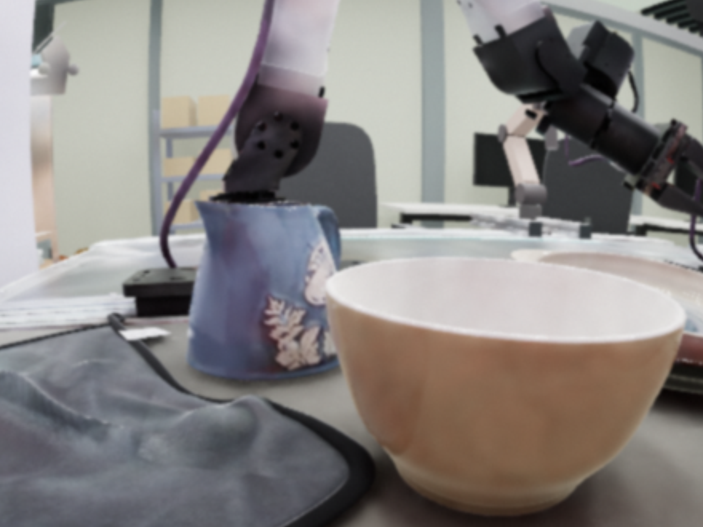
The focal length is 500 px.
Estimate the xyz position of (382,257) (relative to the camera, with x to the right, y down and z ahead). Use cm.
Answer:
(3.9, -0.7, 63.6)

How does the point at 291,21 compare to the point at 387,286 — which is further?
the point at 291,21

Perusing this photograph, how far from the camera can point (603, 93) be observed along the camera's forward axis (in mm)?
453

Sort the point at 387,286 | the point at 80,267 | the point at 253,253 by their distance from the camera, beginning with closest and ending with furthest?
the point at 387,286, the point at 253,253, the point at 80,267

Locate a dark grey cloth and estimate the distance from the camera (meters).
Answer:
(7, 439), 0.165 meters

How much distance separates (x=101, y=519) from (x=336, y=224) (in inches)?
9.54

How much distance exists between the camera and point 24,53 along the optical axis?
21.53 inches

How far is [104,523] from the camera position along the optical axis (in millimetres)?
121

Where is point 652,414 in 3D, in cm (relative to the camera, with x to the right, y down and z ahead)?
(14.5, 6.7, 20.3)

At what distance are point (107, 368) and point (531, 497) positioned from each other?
0.717 ft

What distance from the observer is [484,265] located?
8.48 inches

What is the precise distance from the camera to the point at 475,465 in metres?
0.120

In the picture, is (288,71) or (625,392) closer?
(625,392)

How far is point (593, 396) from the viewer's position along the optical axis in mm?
106

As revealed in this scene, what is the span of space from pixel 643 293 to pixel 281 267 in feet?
0.541

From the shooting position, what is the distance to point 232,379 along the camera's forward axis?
24.2cm

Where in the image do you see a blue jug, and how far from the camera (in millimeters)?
(259, 257), 246 millimeters

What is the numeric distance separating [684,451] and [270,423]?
17.4cm

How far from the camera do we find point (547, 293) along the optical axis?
0.205m
